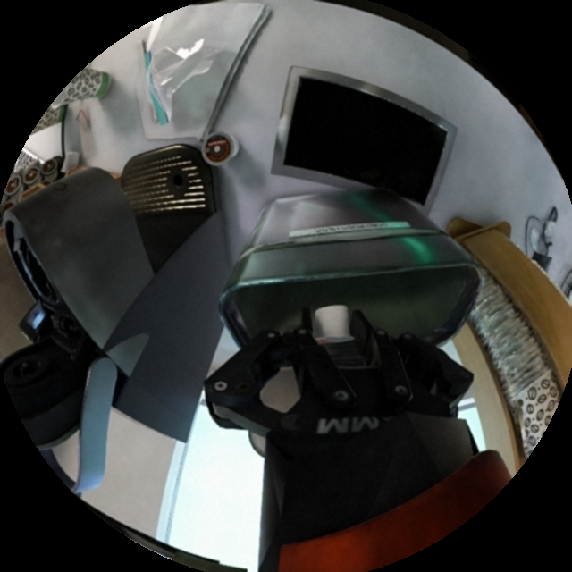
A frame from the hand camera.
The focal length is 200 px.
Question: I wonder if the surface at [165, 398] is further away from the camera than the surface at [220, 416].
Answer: yes

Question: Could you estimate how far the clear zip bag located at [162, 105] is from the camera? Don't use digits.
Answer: eighteen centimetres

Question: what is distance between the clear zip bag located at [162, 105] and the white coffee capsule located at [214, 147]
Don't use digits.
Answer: fourteen centimetres

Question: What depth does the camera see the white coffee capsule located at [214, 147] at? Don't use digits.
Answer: twenty-two centimetres

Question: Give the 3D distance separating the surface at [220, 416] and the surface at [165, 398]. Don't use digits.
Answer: seventeen centimetres

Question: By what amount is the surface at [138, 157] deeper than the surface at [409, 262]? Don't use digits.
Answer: eleven centimetres

